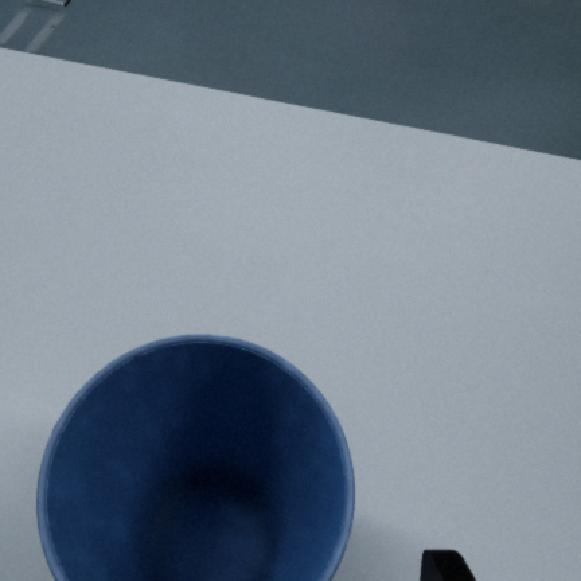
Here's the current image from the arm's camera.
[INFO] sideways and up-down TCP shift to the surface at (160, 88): 4 centimeters to the left; 12 centimeters up
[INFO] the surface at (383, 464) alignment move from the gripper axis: 7 centimeters to the right; 5 centimeters down
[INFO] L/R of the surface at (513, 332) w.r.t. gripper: Right
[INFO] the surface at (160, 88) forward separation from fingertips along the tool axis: 29 centimeters
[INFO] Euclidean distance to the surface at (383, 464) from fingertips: 15 centimeters
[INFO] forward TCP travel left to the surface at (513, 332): 16 centimeters
